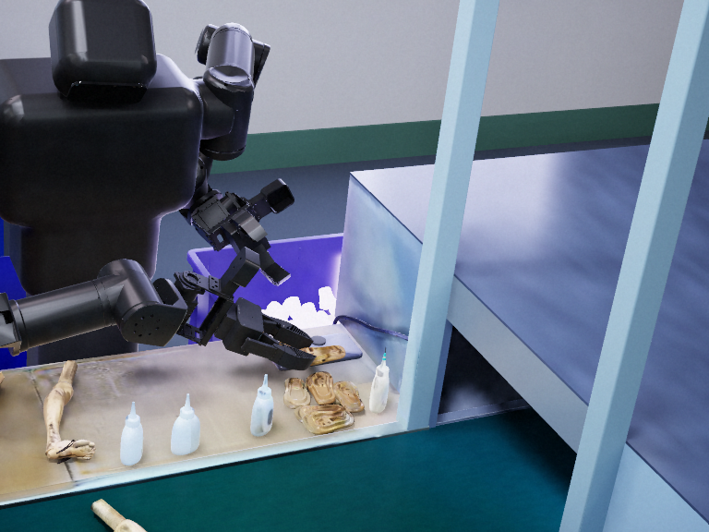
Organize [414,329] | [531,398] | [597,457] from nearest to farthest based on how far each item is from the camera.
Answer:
1. [597,457]
2. [531,398]
3. [414,329]

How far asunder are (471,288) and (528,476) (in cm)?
32.1

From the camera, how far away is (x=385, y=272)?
2.183m

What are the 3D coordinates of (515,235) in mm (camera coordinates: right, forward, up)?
(260, 2110, 48)

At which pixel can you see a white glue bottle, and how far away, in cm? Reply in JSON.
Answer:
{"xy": [376, 405], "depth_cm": 211.4}

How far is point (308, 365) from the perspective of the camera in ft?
6.993

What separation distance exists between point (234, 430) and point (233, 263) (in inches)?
10.35

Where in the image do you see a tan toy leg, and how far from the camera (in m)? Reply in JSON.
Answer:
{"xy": [56, 408], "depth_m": 1.985}

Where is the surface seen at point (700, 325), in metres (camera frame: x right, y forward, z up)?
(0.507, 1.914, -0.087)

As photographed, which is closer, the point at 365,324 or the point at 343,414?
the point at 343,414

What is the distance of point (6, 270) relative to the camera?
2.973 metres

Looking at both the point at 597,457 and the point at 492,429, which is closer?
the point at 597,457

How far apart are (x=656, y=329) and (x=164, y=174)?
2.675 feet

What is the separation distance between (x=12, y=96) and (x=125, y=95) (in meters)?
0.169

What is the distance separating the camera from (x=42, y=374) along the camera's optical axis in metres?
2.118

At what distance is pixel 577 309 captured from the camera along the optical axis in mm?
1915

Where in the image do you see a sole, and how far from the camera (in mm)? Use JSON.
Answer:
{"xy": [334, 351], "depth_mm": 2166}

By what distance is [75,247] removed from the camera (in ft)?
7.045

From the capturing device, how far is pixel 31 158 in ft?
6.565

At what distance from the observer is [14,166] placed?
6.566 ft
